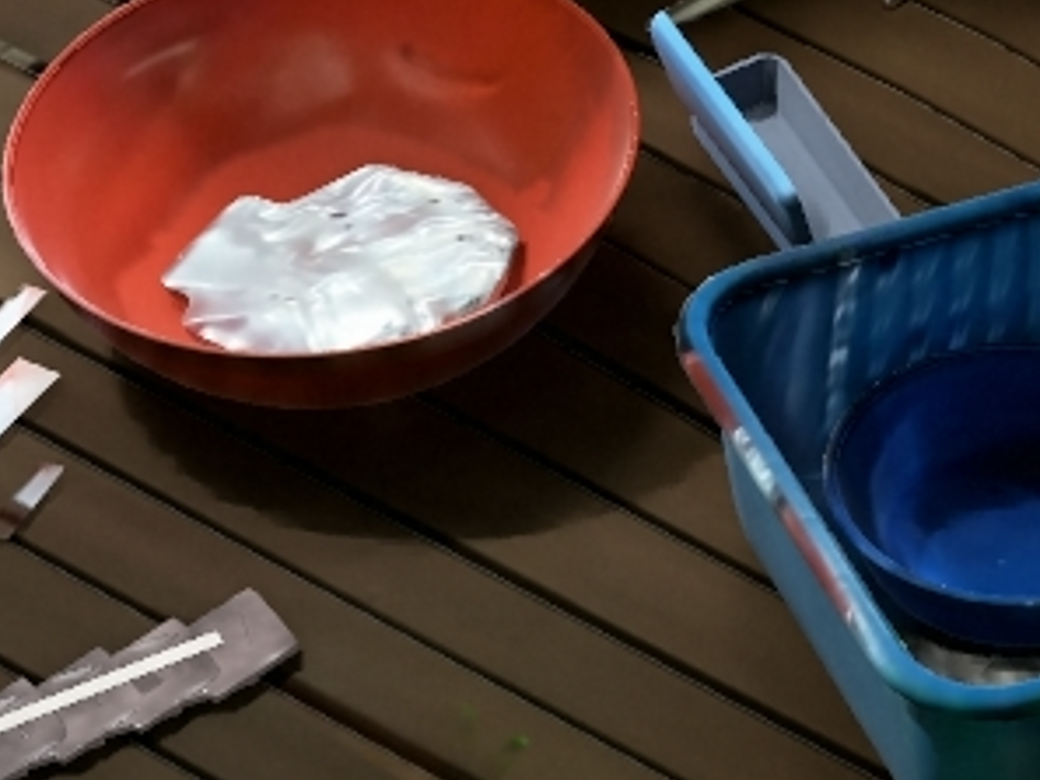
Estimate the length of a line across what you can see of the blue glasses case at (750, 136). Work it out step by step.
Real span ≈ 5.8 cm
Edge pixels: (714, 163), (808, 94)
Span in pixels = √((808 - 714)² + (163 - 94)²) = 117 px
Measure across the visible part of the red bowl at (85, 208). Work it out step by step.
Real span ≈ 28.8 cm
Edge pixels: (4, 176), (629, 176)
Span in pixels = 629 - 4 = 625 px
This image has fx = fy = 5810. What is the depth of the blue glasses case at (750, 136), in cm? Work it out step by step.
Depth = focal length · real span / span in pixels = 5810 · 5.8 / 117 = 288.0 cm
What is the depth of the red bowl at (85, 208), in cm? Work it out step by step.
Depth = focal length · real span / span in pixels = 5810 · 28.8 / 625 = 267.7 cm
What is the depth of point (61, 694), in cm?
250.4
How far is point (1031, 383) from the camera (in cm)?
259.5
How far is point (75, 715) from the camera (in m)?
2.496
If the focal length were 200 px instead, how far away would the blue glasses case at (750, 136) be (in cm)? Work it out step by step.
Depth = focal length · real span / span in pixels = 200 · 5.8 / 117 = 9.9 cm
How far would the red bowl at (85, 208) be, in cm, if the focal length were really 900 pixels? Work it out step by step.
Depth = focal length · real span / span in pixels = 900 · 28.8 / 625 = 41.5 cm
